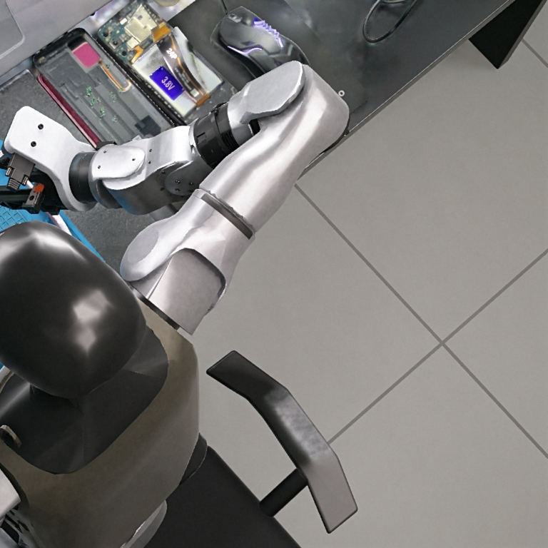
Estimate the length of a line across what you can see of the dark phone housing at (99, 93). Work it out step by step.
Real size ≈ 7.2 cm
Opposite edges: (78, 115), (124, 71)
Apparent size = √((124 − 78)² + (115 − 71)²) = 64 px
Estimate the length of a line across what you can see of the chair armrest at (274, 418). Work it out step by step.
Real size ≈ 23.9 cm
Opposite edges: (226, 354), (350, 517)
Apparent size = √((350 − 226)² + (517 − 354)²) = 205 px
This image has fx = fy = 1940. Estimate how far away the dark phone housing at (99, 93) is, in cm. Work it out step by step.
Distance from the camera = focal length × real size ÷ apparent size = 1940 × 7.2 ÷ 64 = 218.2 cm
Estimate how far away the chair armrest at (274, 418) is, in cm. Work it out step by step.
Distance from the camera = focal length × real size ÷ apparent size = 1940 × 23.9 ÷ 205 = 226.2 cm
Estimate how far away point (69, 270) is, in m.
1.46
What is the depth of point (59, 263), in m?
1.46
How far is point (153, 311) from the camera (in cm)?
167.2
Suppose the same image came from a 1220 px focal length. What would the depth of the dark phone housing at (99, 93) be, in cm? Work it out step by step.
Distance from the camera = focal length × real size ÷ apparent size = 1220 × 7.2 ÷ 64 = 137.2 cm
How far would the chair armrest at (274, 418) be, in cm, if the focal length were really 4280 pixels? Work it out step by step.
Distance from the camera = focal length × real size ÷ apparent size = 4280 × 23.9 ÷ 205 = 499.0 cm
